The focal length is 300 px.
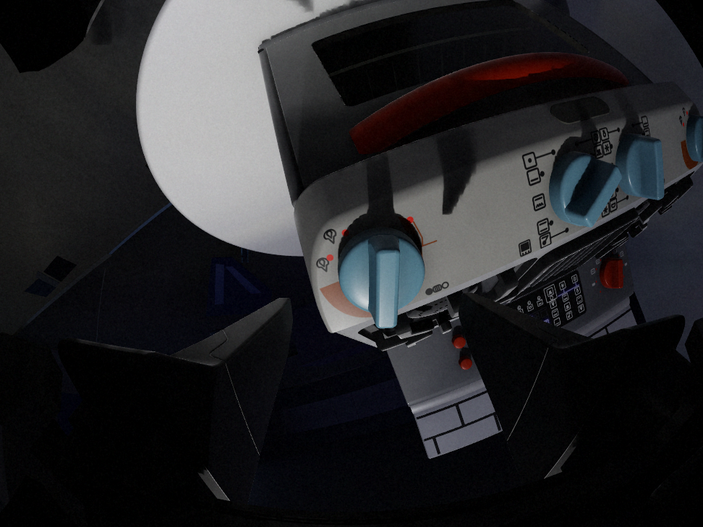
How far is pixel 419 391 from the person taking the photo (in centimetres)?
31.9

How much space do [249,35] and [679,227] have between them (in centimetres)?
114.0

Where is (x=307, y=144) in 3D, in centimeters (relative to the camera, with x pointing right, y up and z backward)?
(-3.0, 8.2, -19.2)

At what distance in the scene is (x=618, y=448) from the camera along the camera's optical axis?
3.2 centimetres

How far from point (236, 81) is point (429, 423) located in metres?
0.514

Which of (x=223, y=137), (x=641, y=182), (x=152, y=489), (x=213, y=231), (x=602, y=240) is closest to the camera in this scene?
(x=152, y=489)

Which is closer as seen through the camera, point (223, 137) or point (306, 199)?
point (306, 199)

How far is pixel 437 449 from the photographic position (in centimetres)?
30.4

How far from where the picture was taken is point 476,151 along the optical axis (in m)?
0.128

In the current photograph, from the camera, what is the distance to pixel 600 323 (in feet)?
0.973

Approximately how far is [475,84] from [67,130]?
189.0cm

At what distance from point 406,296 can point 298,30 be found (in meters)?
0.352

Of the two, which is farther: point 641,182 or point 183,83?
point 183,83

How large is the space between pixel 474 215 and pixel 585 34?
0.301 m

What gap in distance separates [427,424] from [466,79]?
355mm

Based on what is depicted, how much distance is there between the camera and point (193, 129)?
375 millimetres

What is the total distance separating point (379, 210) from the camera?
5.17 inches

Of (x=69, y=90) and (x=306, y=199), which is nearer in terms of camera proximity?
(x=306, y=199)

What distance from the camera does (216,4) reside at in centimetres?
22.5

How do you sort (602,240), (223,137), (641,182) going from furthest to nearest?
(223,137)
(602,240)
(641,182)

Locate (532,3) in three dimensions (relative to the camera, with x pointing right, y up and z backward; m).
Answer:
(0.221, 0.315, -0.212)

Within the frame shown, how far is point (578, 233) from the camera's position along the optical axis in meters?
0.144

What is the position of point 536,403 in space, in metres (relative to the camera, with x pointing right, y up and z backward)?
(0.048, -0.036, -0.061)
